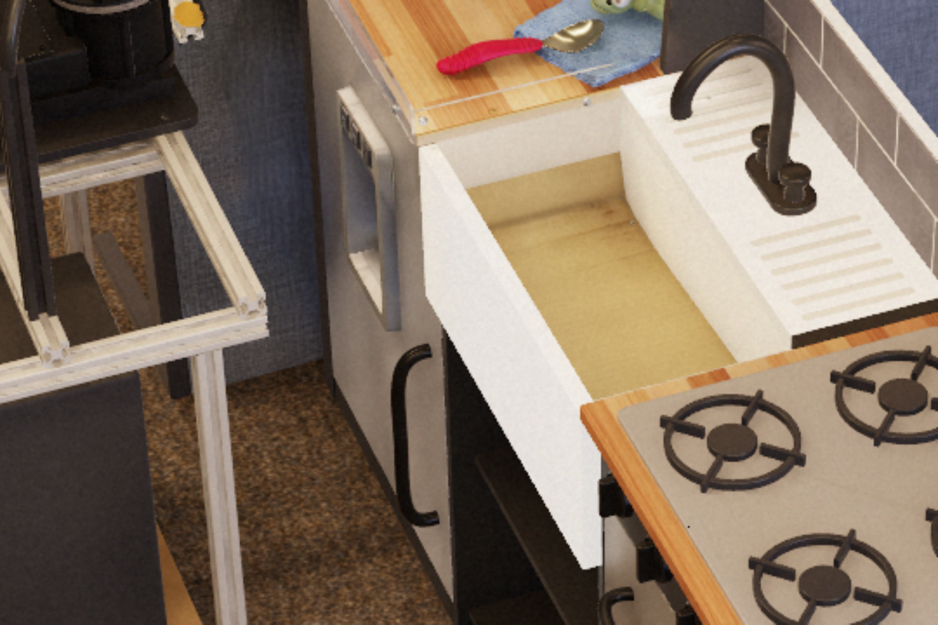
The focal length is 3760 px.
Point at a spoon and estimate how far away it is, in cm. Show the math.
Pixel: (572, 40)
Endpoints: (436, 65), (602, 32)
Size in the image = √((602 - 436)² + (65 - 32)²) = 169 px
True size ≈ 13.0 cm
Distance from the camera = focal length · true size / size in the image = 3760 · 13.0 / 169 = 289.2 cm
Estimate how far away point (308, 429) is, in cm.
335.9
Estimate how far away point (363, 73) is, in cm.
298.8
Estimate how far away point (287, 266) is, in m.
3.365
